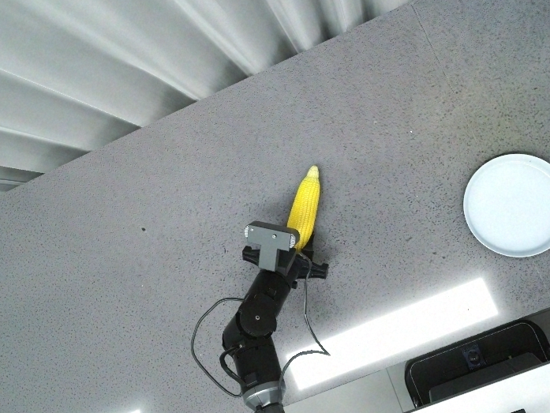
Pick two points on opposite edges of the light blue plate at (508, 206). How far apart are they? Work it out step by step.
Real span: about 16.9 cm
Opposite edges: (518, 153), (518, 257)
Span in the image = 257 - 153 = 104 px
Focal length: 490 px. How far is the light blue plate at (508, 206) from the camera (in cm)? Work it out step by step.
Depth = focal length * real span / span in the image = 490 * 16.9 / 104 = 79.6 cm
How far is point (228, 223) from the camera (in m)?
0.90
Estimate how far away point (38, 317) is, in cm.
95.5
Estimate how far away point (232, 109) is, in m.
0.91
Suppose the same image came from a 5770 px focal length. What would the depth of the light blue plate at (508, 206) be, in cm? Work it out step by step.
Depth = focal length * real span / span in the image = 5770 * 16.9 / 104 = 937.6 cm
